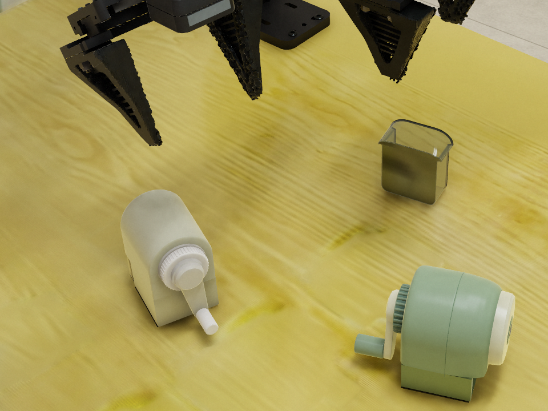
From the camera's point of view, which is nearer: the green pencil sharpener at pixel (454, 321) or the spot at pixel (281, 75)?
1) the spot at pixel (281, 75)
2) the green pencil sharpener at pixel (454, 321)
2)

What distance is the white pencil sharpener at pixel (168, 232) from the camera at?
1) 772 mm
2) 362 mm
1)

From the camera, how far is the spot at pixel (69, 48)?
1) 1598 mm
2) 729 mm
2)

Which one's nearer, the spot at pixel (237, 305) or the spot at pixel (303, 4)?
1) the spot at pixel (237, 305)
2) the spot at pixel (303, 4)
1)

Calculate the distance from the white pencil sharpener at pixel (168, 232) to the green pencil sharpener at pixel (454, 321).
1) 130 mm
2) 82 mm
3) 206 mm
3)

